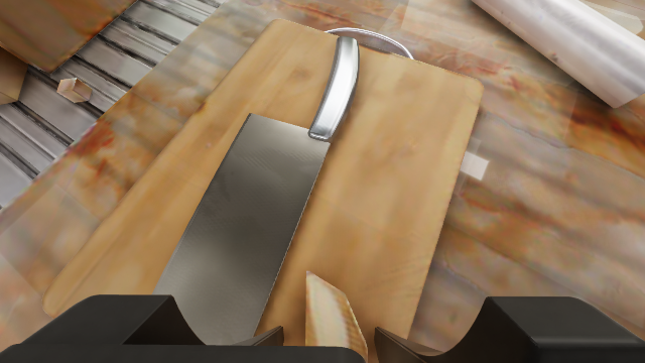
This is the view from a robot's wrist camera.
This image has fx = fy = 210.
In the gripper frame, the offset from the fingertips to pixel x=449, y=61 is 13.4cm right, 19.5cm up and 16.0cm forward.
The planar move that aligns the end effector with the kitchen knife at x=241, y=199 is 6.9cm left and 7.1cm up.
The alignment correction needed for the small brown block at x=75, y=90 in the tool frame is 26.6cm left and 16.2cm up.
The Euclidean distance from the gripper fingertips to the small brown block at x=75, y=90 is 33.7cm.
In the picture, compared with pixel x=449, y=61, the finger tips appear lower.
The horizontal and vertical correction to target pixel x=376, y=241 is 3.5cm right and 4.4cm up.
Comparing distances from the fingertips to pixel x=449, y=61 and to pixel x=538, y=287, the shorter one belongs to pixel x=538, y=287.
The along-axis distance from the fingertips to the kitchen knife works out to 5.1cm.
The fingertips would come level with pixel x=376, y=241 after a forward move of 3.5cm.
